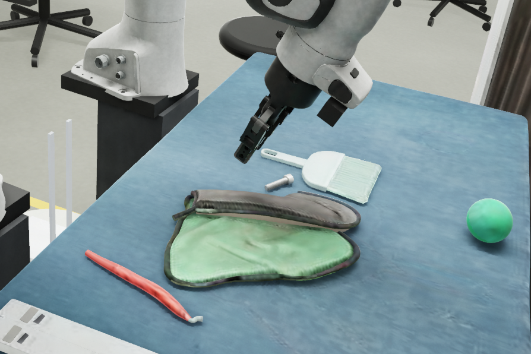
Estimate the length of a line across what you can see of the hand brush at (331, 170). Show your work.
True size ≈ 19.4 cm
Edge pixels: (261, 149), (374, 184)
Size in the image = √((374 − 261)² + (184 − 149)²) = 118 px
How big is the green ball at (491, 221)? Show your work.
True size ≈ 6.2 cm
Edge pixels: (473, 204), (506, 236)
Size in the image = √((506 − 473)² + (236 − 204)²) = 46 px
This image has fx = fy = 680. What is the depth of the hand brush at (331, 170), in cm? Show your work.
Depth = focal length × true size ÷ size in the image = 680 × 19.4 ÷ 118 = 111.8 cm
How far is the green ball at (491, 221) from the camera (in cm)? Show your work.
Depth = focal length × true size ÷ size in the image = 680 × 6.2 ÷ 46 = 91.7 cm
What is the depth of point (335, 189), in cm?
105.5
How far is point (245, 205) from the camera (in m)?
0.958
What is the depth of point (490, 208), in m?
0.961
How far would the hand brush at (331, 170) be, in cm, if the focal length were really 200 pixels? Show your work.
Depth = focal length × true size ÷ size in the image = 200 × 19.4 ÷ 118 = 32.9 cm
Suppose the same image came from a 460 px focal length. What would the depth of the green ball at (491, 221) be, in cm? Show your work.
Depth = focal length × true size ÷ size in the image = 460 × 6.2 ÷ 46 = 62.0 cm
